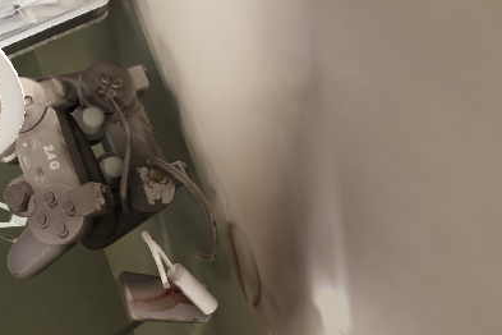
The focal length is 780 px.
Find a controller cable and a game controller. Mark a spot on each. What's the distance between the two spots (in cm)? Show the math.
Controller cable: at (152, 161), depth ≈ 62.9 cm
Game controller: at (59, 225), depth ≈ 58.3 cm
Difference in the image plane ≈ 8.3 cm
Depth difference = 62.9 − 58.3 = 4.6 cm
Total distance = √(difference in the image plane² + depth difference²) = √(8.3² + 4.6²) = 9.5 cm
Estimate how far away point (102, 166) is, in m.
0.637
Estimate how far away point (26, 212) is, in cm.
59.9
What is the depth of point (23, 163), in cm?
60.1
